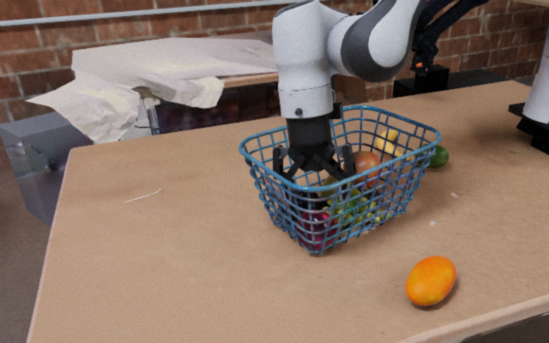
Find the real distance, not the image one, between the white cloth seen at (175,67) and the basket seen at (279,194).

approx 1432mm

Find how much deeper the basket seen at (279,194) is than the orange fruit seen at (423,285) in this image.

Approximately 98mm.

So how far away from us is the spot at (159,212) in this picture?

942mm from the camera.

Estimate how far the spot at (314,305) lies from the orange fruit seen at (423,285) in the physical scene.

Estimated: 165mm.

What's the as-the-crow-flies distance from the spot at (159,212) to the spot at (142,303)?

They're about 268mm apart.

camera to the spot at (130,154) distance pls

I'd estimate 1204mm.

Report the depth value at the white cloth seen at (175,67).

Around 2006mm.

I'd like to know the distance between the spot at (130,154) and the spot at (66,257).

Looks like 436mm.

